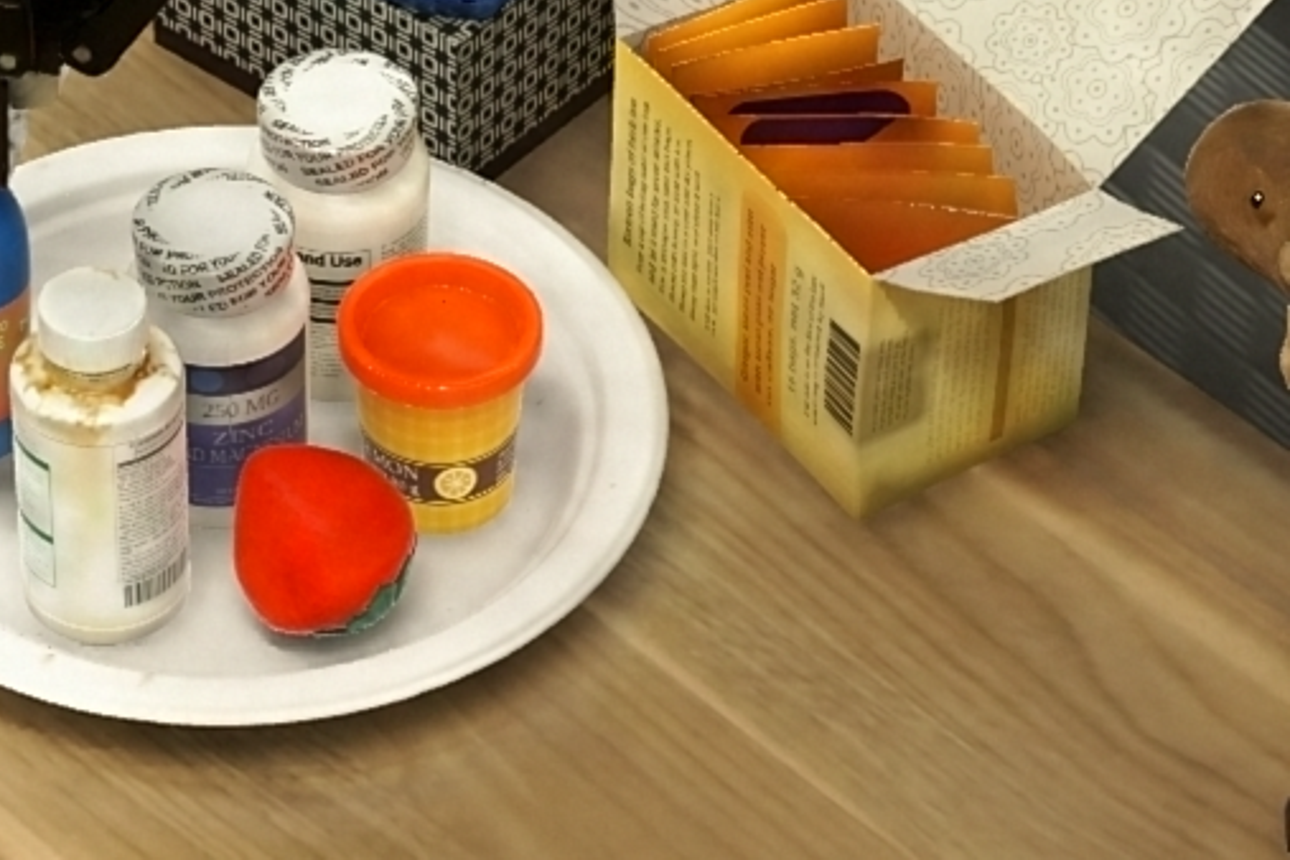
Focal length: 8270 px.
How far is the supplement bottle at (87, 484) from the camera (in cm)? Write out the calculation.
Physical span: about 4.1 cm
Opposite edges: (18, 486), (187, 482)
Span in pixels = sqrt((187 - 18)^2 + (486 - 482)^2) = 169 px
Depth = focal length * physical span / span in pixels = 8270 * 4.1 / 169 = 200.6 cm
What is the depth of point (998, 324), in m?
2.035
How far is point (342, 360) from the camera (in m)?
2.077
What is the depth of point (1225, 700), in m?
1.997
